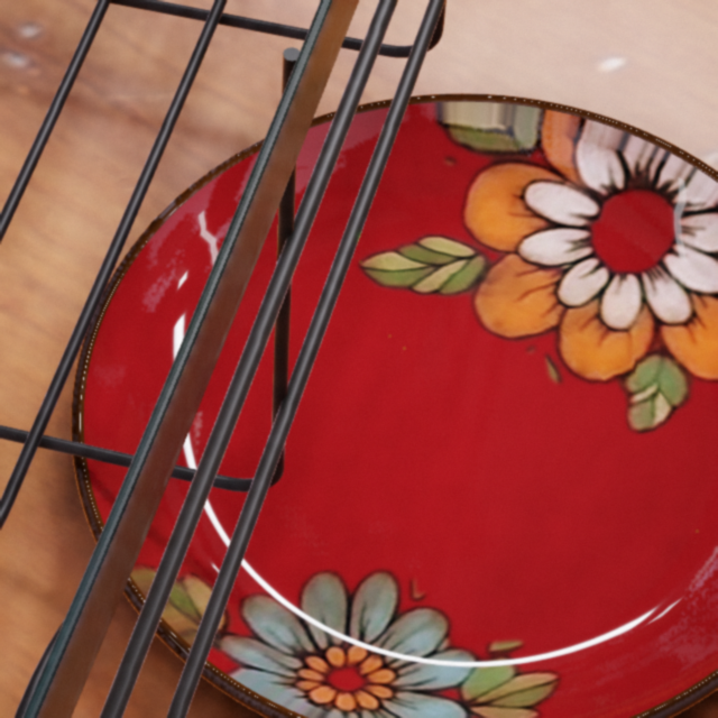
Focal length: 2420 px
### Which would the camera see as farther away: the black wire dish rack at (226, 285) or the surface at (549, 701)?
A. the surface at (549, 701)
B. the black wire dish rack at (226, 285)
A

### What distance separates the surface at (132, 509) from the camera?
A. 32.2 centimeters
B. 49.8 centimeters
A

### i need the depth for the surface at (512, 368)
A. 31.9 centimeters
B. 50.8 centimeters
B

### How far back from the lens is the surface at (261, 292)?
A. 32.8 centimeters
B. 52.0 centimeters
B

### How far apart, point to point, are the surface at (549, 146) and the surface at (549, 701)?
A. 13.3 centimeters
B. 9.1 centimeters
A

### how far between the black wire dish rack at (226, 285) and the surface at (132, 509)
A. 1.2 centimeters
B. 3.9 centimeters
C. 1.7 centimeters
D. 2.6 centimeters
B

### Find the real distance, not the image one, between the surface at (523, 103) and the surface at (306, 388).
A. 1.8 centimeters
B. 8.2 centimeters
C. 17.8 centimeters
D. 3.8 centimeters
B

